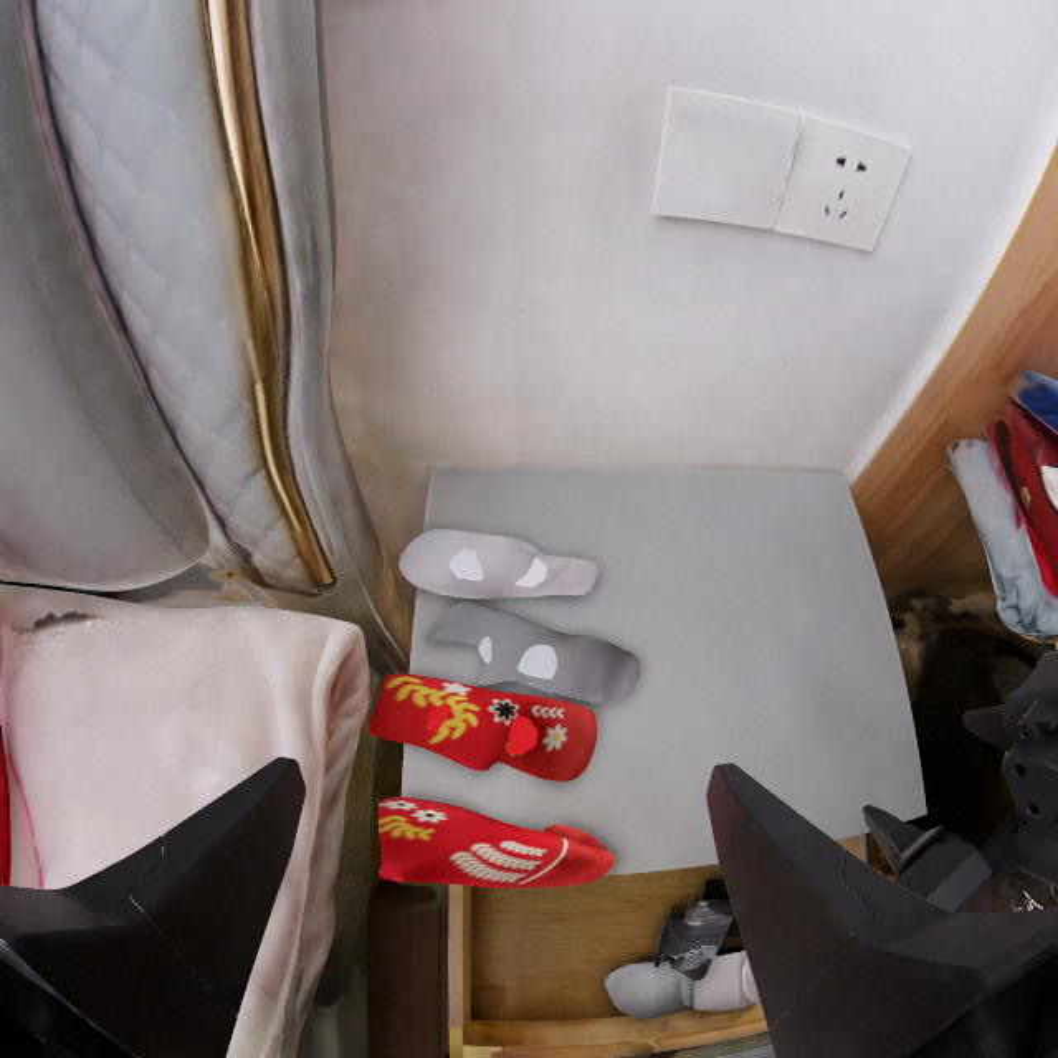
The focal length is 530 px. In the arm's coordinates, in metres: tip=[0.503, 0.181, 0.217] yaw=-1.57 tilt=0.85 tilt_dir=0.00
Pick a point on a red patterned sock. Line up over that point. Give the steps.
Red patterned sock: pixel (432, 840)
Spot straight below the gripper: (519, 812)
Gap right in the image ≈ -0.060 m
Gap up in the image ≈ -0.023 m
Image right, in the arm's axes = (cos(yaw), sin(yaw)) = (cos(-1.57), sin(-1.57)) = (0.001, -1.000)
Image up, in the arm's axes = (-sin(yaw), cos(yaw)) = (1.000, 0.001)
Move = gap right × image right + gap up × image up = -0.060 × (0.001, -1.000) + (-0.023) × (1.000, 0.001) = (-0.023, 0.060) m
Target = tip + move = (0.503, 0.181) + (-0.023, 0.060) = (0.480, 0.241) m
Length of the move = √((-0.023)² + 0.060²) = 0.064 m
Already lined up (within 0.02 m)? 0.064 ≥ 0.02, so no
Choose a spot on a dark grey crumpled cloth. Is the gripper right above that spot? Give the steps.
Dark grey crumpled cloth: pixel (691, 949)
Spot straight below the gripper: (519, 812)
Gap right in the image ≈ 0.144 m
Gap up in the image ≈ -0.132 m
Image right, in the arm's axes = (cos(yaw), sin(yaw)) = (cos(-1.57), sin(-1.57)) = (0.001, -1.000)
Image up, in the arm's axes = (-sin(yaw), cos(yaw)) = (1.000, 0.001)
Move = gap right × image right + gap up × image up = 0.144 × (0.001, -1.000) + (-0.132) × (1.000, 0.001) = (-0.132, -0.144) m
Target = tip + move = (0.503, 0.181) + (-0.132, -0.144) = (0.371, 0.037) m
Length of the move = √((-0.132)² + (-0.144)²) = 0.195 m
Lined up (within 0.02 m)? 0.195 ≥ 0.02, so no
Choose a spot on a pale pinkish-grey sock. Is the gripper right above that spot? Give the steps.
Pale pinkish-grey sock: pixel (500, 572)
Spot straight below the gripper: (519, 812)
Gap right in the image ≈ -0.017 m
Gap up in the image ≈ 0.187 m
Image right, in the arm's axes = (cos(yaw), sin(yaw)) = (cos(-1.57), sin(-1.57)) = (0.001, -1.000)
Image up, in the arm's axes = (-sin(yaw), cos(yaw)) = (1.000, 0.001)
Move = gap right × image right + gap up × image up = -0.017 × (0.001, -1.000) + 0.187 × (1.000, 0.001) = (0.187, 0.017) m
Target = tip + move = (0.503, 0.181) + (0.187, 0.017) = (0.690, 0.198) m
Length of the move = √(0.187² + 0.017²) = 0.188 m
Lined up (within 0.02 m)? 0.188 ≥ 0.02, so no
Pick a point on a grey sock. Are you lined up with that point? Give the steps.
Grey sock: pixel (576, 671)
Spot straight below the gripper: (519, 812)
Gap right in the image ≈ 0.042 m
Gap up in the image ≈ 0.104 m
Image right, in the arm's axes = (cos(yaw), sin(yaw)) = (cos(-1.57), sin(-1.57)) = (0.001, -1.000)
Image up, in the arm's axes = (-sin(yaw), cos(yaw)) = (1.000, 0.001)
Move = gap right × image right + gap up × image up = 0.042 × (0.001, -1.000) + 0.104 × (1.000, 0.001) = (0.104, -0.042) m
Target = tip + move = (0.503, 0.181) + (0.104, -0.042) = (0.607, 0.139) m
Length of the move = √(0.104² + (-0.042)²) = 0.112 m
Lined up (within 0.02 m)? 0.112 ≥ 0.02, so no
